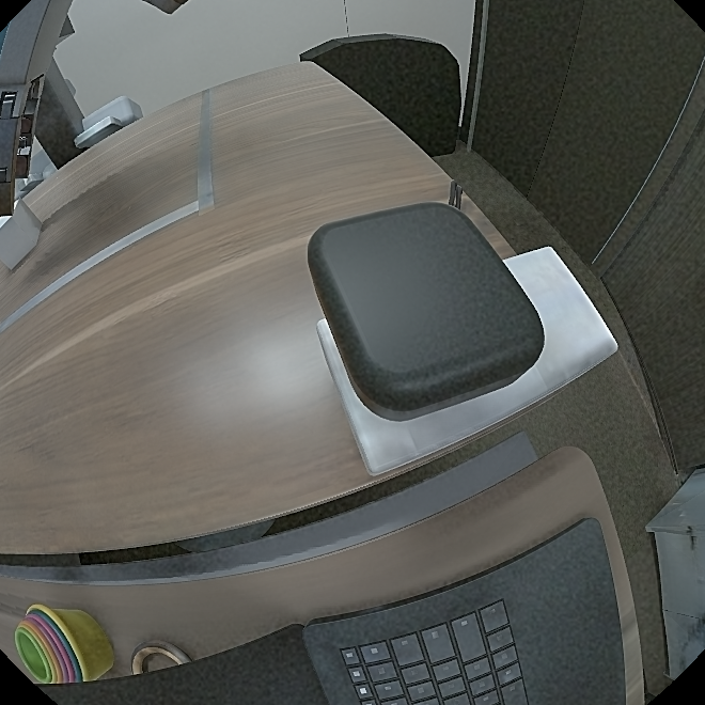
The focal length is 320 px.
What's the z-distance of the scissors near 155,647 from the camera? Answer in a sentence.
It's roughly 0.138m from the lens.

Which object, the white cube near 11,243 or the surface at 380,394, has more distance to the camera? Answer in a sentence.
The white cube near 11,243 is more distant.

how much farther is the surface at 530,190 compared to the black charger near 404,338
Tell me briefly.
Looks like 1.304m.

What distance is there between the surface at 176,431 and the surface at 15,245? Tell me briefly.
Best guess: 0.438m.

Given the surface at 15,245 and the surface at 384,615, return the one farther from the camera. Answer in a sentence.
That would be the surface at 15,245.

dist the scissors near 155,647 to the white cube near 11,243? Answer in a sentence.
My estimate is 0.521m.

